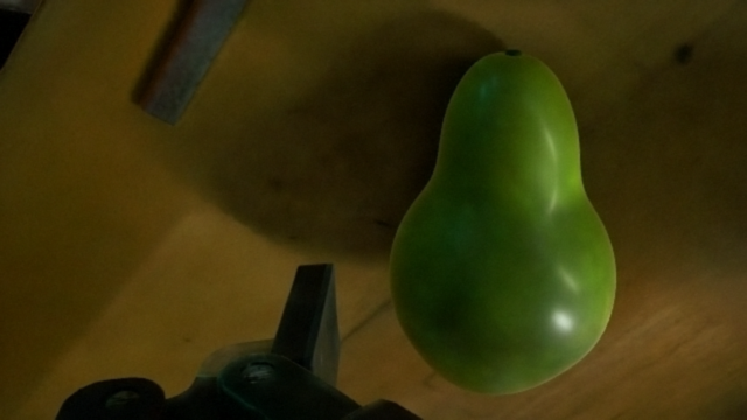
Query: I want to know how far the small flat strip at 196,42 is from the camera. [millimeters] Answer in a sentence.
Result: The range from the camera to the small flat strip at 196,42 is 203 mm.
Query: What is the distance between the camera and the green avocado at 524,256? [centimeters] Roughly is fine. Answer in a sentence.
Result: In camera coordinates, the green avocado at 524,256 has a depth of 19 cm.
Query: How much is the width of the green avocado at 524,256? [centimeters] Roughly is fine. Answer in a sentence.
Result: Width-wise, the green avocado at 524,256 comes in at 6 cm.
